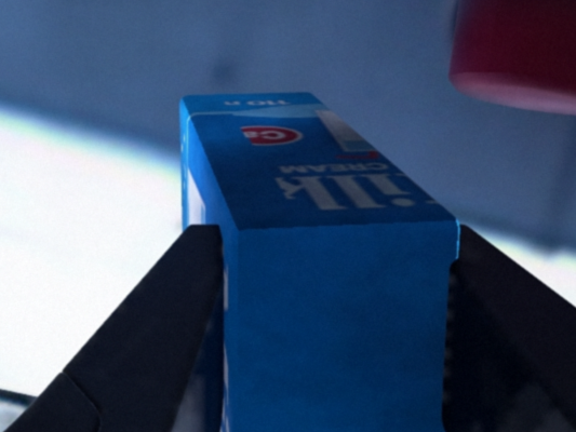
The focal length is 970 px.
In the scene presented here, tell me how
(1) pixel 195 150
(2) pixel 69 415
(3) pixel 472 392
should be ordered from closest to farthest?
(2) pixel 69 415 < (3) pixel 472 392 < (1) pixel 195 150

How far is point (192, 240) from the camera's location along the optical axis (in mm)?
105

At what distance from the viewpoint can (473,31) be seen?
0.148 metres

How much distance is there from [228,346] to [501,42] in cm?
6.7

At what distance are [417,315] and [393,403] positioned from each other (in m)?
0.010

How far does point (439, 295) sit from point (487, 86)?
5.6 cm

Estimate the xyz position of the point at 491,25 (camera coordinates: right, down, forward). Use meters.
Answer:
(0.030, -0.028, 0.145)

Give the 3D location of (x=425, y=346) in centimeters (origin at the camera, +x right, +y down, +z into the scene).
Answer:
(1.5, 1.4, 10.4)

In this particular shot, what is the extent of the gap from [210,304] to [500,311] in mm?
27

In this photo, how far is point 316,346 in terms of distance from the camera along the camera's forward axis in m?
0.102

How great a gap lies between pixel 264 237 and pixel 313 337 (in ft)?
0.041

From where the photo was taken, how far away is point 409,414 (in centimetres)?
10.7

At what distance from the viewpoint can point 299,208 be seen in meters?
0.102

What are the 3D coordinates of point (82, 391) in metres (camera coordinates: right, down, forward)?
(-0.017, 0.014, 0.077)

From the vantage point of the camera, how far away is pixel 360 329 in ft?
0.336

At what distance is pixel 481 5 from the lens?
0.481ft

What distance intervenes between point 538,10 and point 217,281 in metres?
0.072

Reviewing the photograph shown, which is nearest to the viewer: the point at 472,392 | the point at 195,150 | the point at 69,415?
the point at 69,415

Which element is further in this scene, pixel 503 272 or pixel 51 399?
pixel 503 272

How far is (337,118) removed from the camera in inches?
5.83

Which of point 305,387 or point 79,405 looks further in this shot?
point 305,387

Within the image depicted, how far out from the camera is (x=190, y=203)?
5.90 inches
